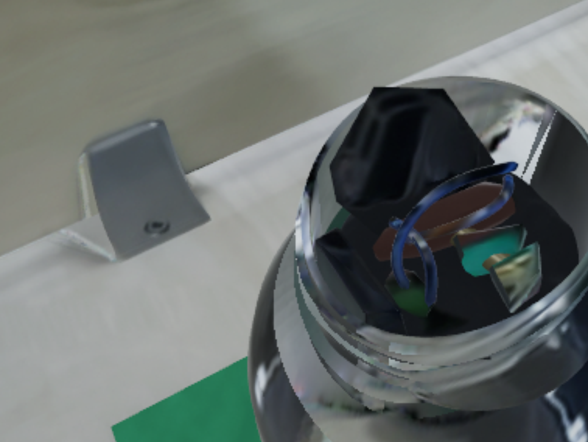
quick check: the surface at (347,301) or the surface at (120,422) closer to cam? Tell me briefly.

The surface at (347,301) is closer to the camera.

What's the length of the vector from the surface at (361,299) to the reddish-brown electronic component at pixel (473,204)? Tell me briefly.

Just about 0.036 meters.

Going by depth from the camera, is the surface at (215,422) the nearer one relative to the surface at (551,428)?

No.

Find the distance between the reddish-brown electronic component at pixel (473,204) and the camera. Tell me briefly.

0.222 meters or so.

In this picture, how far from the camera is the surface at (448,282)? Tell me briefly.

The surface at (448,282) sits about 0.226 meters away.

